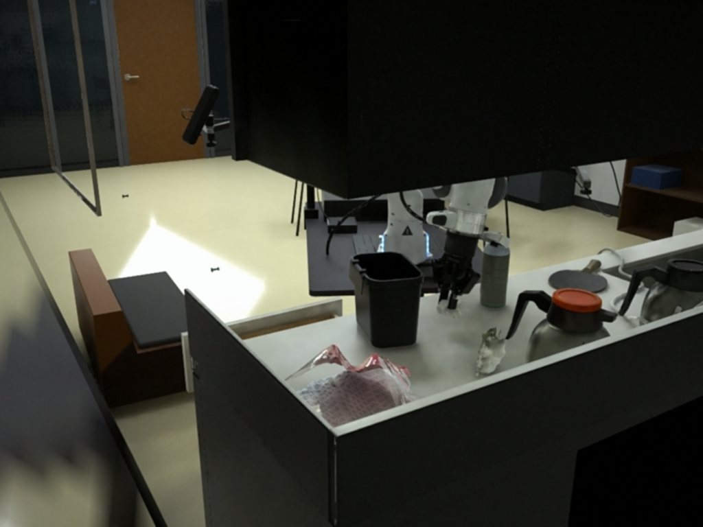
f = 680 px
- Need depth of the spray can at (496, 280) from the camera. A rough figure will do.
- ~1.7 meters
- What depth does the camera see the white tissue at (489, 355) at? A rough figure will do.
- ~1.4 meters
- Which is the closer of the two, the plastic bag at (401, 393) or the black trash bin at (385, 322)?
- the plastic bag
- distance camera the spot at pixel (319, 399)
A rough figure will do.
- ~1.2 meters
